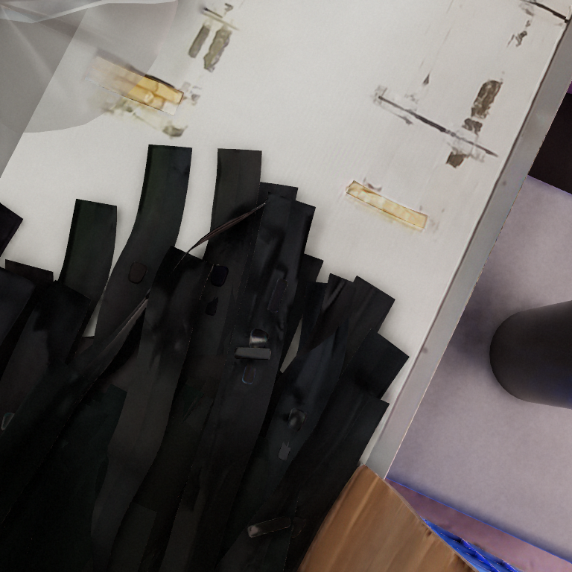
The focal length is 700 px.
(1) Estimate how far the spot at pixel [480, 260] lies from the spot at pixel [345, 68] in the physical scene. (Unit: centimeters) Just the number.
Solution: 16.5
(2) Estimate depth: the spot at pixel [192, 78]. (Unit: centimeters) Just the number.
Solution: 49.2
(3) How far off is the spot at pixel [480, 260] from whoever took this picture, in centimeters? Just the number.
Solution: 48.3
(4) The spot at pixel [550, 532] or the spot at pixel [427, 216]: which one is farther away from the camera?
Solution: spot at pixel [550, 532]
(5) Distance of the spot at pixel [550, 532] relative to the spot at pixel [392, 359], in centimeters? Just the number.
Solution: 63.2
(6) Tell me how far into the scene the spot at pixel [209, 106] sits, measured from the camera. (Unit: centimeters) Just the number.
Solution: 49.0
